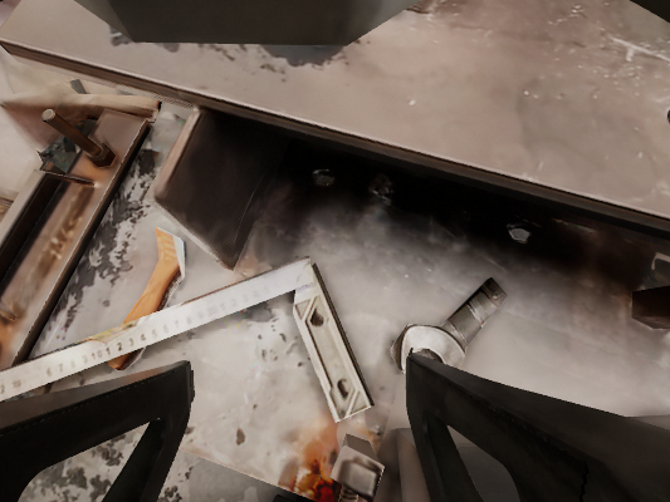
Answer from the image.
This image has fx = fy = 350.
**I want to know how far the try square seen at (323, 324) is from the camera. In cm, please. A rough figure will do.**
About 31 centimetres

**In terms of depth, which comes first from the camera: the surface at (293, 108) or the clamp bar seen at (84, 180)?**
The surface at (293, 108)

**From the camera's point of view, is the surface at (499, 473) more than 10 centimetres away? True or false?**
True

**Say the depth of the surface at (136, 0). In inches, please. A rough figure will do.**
About 1 inch

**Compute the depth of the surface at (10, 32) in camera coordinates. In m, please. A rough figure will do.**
About 0.20 metres

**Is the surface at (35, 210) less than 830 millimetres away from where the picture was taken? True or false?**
True

